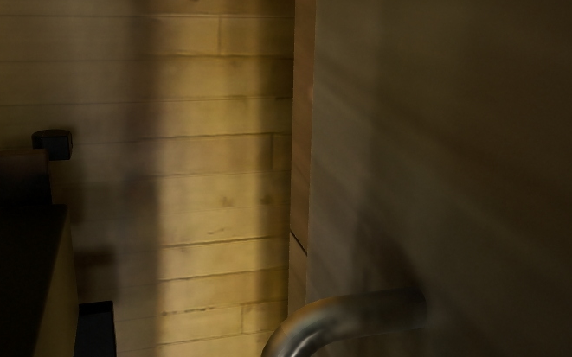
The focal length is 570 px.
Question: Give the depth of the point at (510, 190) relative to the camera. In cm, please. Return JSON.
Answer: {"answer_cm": 7.9}

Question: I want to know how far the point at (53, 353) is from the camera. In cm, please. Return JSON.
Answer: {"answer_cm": 51.0}

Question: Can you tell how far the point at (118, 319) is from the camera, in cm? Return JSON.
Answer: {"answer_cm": 88.6}

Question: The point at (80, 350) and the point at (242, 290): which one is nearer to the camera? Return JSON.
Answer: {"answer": "point at (80, 350)"}

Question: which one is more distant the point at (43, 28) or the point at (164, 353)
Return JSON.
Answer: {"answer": "point at (164, 353)"}

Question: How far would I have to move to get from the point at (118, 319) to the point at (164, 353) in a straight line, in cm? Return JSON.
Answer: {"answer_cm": 10.0}

